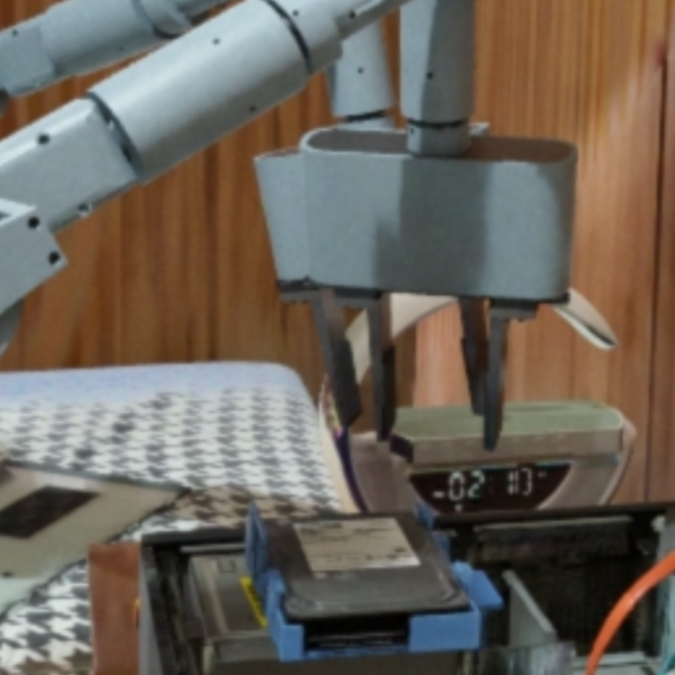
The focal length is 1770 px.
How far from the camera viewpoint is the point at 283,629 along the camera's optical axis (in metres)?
0.975

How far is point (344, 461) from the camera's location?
1270mm

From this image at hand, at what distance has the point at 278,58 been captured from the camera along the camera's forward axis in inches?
33.87

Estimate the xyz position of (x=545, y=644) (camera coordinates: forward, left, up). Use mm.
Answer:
(1049, -122, -179)

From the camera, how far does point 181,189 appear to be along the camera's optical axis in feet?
7.639

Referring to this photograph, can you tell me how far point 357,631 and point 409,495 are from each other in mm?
304

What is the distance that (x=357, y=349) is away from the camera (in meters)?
1.263

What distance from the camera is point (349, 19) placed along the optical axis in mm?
884

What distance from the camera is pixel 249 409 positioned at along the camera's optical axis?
2.119m

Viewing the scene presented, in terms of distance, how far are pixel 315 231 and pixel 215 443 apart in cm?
99.6

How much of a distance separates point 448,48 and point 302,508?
2.994 feet

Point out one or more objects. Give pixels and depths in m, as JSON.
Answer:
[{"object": "silver hard drive", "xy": [349, 563], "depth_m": 1.040}]

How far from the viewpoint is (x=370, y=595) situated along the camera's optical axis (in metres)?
0.997

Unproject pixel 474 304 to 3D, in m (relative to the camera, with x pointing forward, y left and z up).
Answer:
(1.147, -0.089, 0.021)
